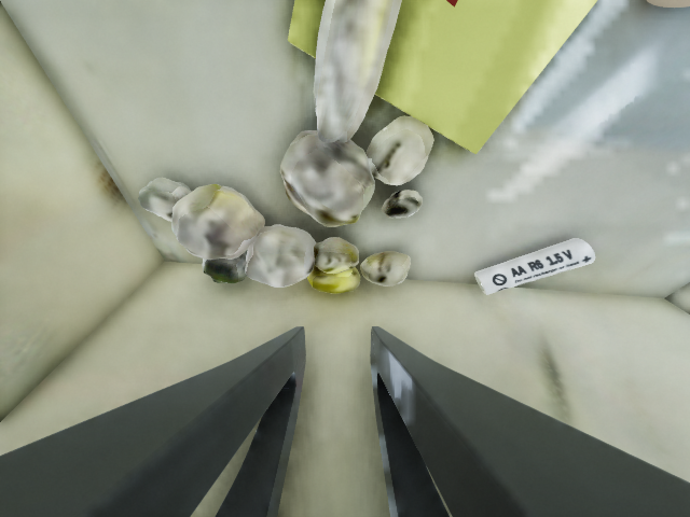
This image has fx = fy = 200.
### What's the camera depth reading for point 634,58?
Approximately 6.6 cm

### What's the camera depth reading for point 23,290?
Approximately 7.1 cm

### What's the camera depth reading for point 194,252?
Approximately 9.0 cm

